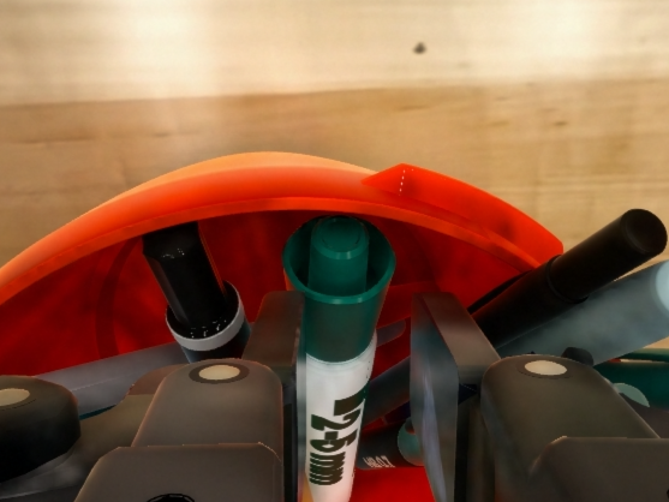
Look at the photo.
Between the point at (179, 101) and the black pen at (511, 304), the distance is 10.2 cm.
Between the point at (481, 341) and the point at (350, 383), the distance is 5.3 cm.
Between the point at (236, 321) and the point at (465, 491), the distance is 4.5 cm.
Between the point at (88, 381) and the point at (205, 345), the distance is 2.3 cm.
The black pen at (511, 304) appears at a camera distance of 10.1 cm.
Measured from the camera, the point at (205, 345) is 10.6 cm away.
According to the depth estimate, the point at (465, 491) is 7.8 cm from the camera.
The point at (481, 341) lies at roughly 8.5 cm from the camera.
